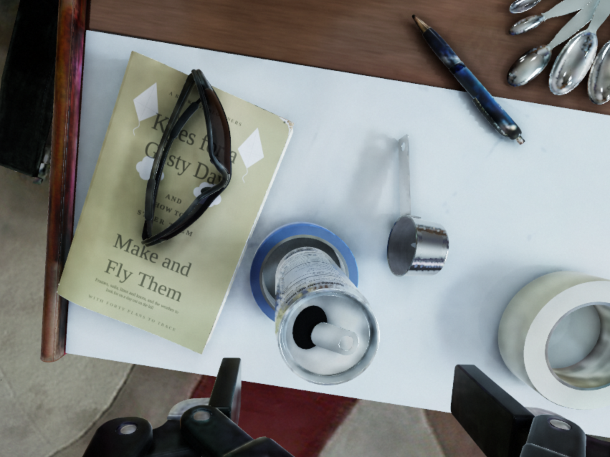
- how far from the speckled cylinder at (x=315, y=296) are the gripper tips right now
1. 36.6 centimeters 2. 18.4 centimeters 3. 4.7 centimeters 4. 9.3 centimeters
- 3.
- how far from the yellow-green book at (x=152, y=289) are the gripper tips right now
1. 20.7 centimeters 2. 65.1 centimeters 3. 36.7 centimeters
- 1.
- how far from the dark pen at (x=477, y=94) are the gripper tips right now
1. 27.9 centimeters 2. 39.9 centimeters
- 1.
- how far from the spot at pixel (x=593, y=432) are the gripper tips right now
1. 9.0 centimeters 2. 38.0 centimeters 3. 78.3 centimeters 4. 18.5 centimeters
- 2.
